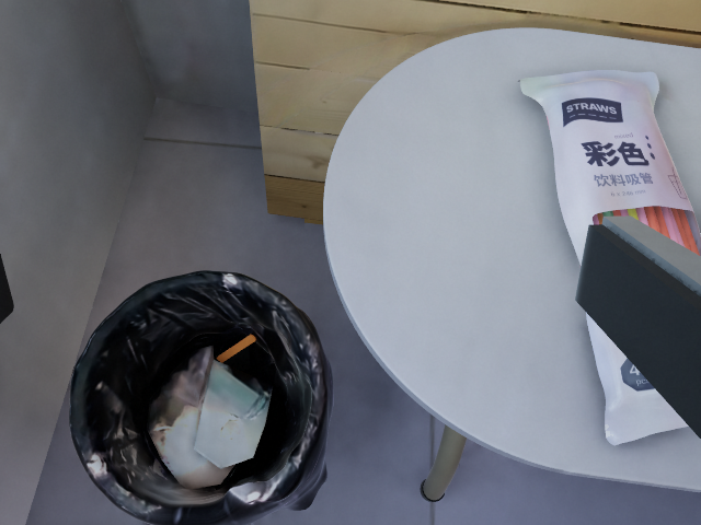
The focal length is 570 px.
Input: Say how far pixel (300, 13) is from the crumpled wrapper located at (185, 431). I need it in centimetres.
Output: 45.3 cm
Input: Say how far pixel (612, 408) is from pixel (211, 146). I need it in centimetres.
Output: 76.8 cm
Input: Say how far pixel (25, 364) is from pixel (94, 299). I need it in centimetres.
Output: 18.0 cm
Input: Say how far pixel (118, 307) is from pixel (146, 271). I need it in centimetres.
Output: 30.3 cm
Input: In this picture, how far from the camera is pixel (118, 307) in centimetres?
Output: 56.2 cm
